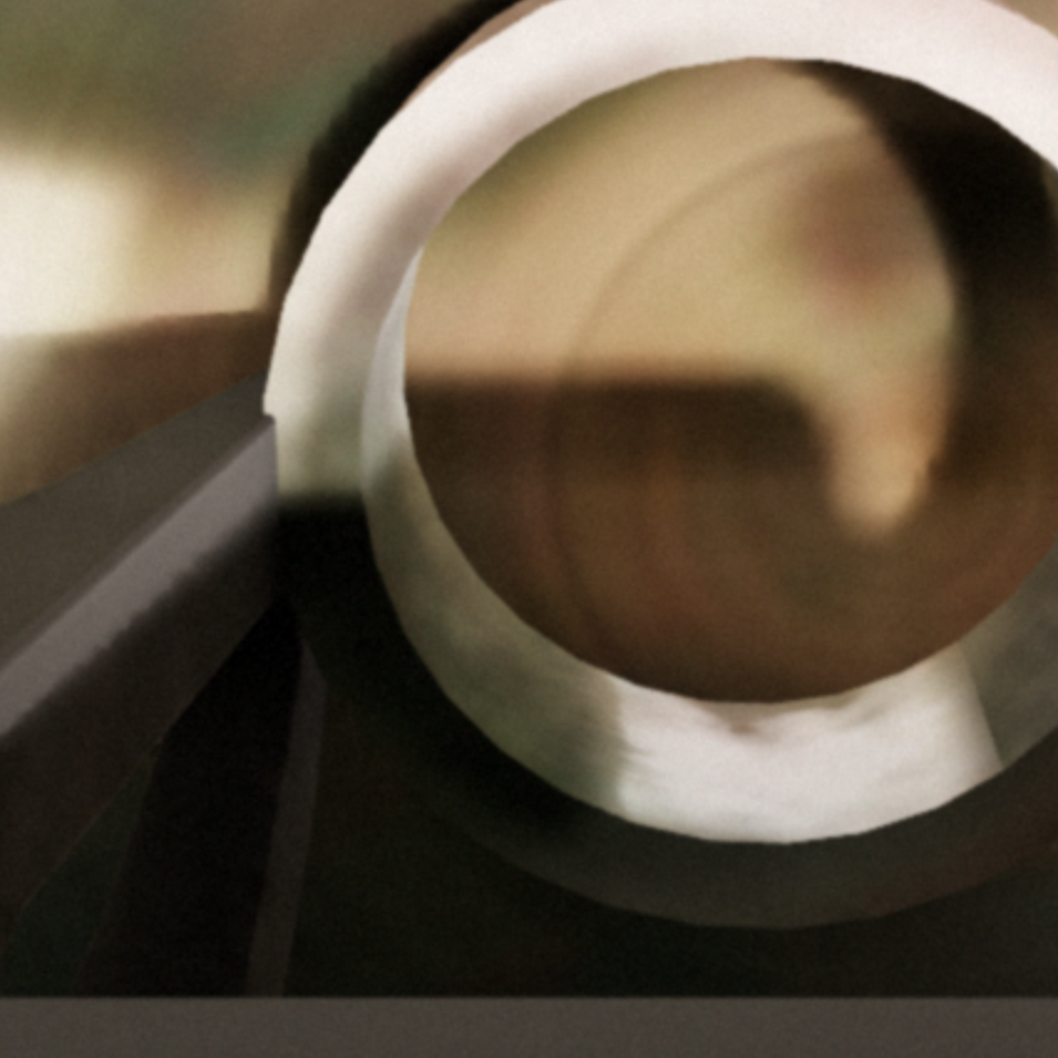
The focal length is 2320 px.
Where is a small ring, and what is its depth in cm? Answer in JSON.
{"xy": [979, 753], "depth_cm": 12.6}
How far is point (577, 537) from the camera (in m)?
0.166
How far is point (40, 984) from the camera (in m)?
0.162
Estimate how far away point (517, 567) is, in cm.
16.5
